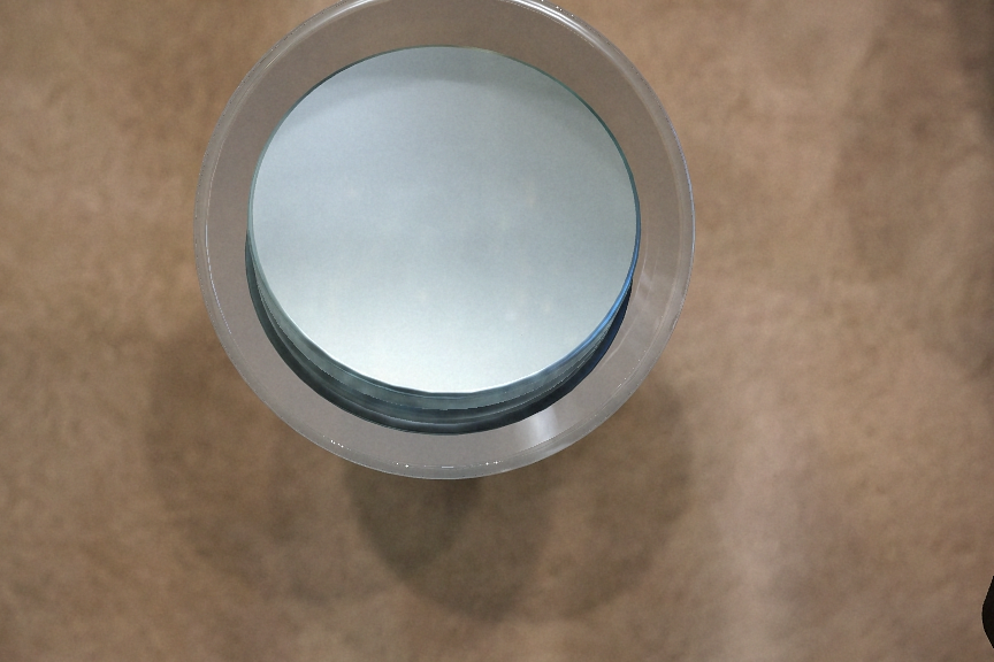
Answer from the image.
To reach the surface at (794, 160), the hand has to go right.
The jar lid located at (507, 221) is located 5.5 cm from the end effector's fingertips.
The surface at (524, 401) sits 4.9 cm from the gripper's fingertips.
